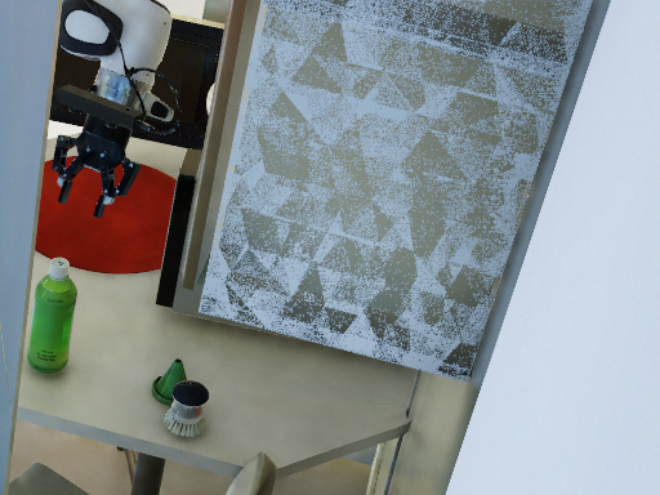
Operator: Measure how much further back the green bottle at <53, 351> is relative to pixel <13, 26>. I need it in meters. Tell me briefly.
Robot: Estimated 1.02 metres.
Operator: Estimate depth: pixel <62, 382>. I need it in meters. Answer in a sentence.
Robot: I'd estimate 2.64 metres.
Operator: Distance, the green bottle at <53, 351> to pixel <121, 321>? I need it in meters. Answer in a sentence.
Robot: They're about 0.20 metres apart.
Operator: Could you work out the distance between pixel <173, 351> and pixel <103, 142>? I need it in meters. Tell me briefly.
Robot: About 0.40 metres.
